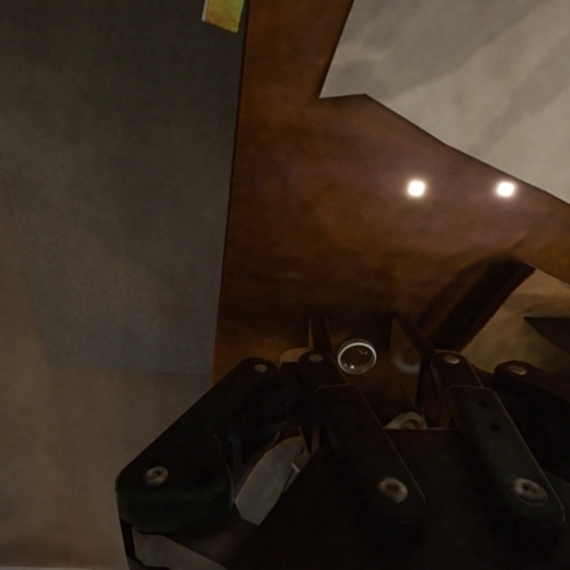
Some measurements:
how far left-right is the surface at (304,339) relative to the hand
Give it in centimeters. 2.3 centimeters left, approximately.
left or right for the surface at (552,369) Right.
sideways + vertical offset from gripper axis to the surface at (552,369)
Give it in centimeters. Move the gripper 9.7 centimeters right and 2.2 centimeters down.
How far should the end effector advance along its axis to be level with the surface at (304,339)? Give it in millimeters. I'd say 5 millimeters.
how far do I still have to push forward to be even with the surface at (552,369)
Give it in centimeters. Approximately 0.6 centimeters.
